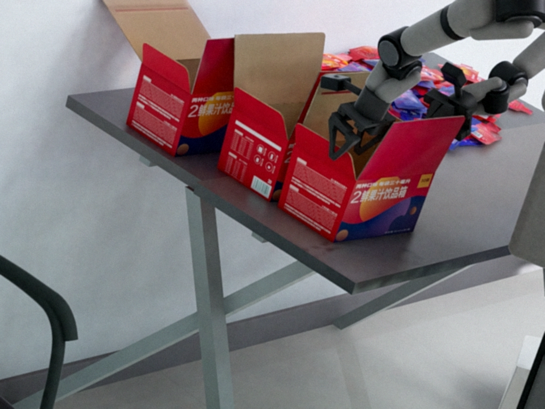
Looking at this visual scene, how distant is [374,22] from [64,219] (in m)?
0.94

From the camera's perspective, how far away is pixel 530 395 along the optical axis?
11.865ft

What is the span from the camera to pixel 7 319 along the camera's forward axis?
158.01 inches

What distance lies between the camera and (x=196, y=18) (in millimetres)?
3875

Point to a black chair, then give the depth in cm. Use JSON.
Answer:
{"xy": [67, 330], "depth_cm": 331.6}

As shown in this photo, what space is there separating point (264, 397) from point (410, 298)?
799 millimetres

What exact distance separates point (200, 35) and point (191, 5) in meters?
0.14

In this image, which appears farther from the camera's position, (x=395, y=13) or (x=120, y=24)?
(x=395, y=13)

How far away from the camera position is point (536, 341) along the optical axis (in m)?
4.76

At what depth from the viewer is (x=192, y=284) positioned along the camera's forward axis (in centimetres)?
443.2

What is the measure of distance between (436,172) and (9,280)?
3.299ft

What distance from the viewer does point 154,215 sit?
4208 millimetres

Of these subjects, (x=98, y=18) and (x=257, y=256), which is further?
(x=257, y=256)

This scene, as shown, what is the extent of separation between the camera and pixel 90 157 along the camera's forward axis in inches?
156.05

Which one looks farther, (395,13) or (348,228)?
(395,13)

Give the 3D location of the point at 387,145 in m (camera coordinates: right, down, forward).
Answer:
(0.206, -0.106, 3.422)

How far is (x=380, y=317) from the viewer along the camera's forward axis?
5.04m

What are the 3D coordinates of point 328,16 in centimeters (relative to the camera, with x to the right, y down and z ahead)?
(12.7, -42.6, 432.5)
